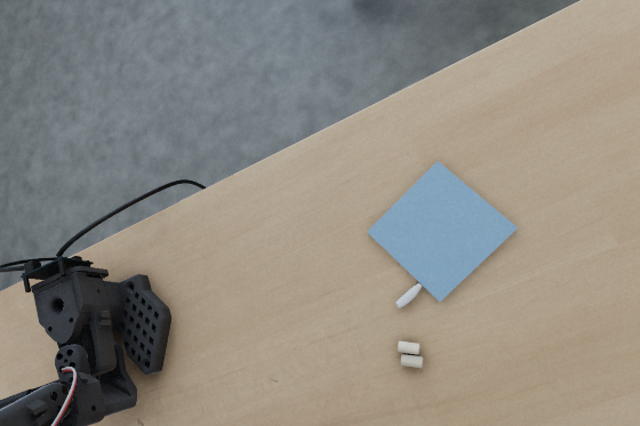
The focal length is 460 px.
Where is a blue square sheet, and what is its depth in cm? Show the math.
Pixel: (453, 226)
Opposite edges: (405, 193), (478, 266)
Size in the image = √((478 − 405)² + (266 − 193)²) = 103 px
True size ≈ 7.6 cm
Distance from the camera = focal length × true size ÷ size in the image = 460 × 7.6 ÷ 103 = 33.9 cm
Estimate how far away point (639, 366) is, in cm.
29.7
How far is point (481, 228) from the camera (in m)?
0.336
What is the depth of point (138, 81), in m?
1.404
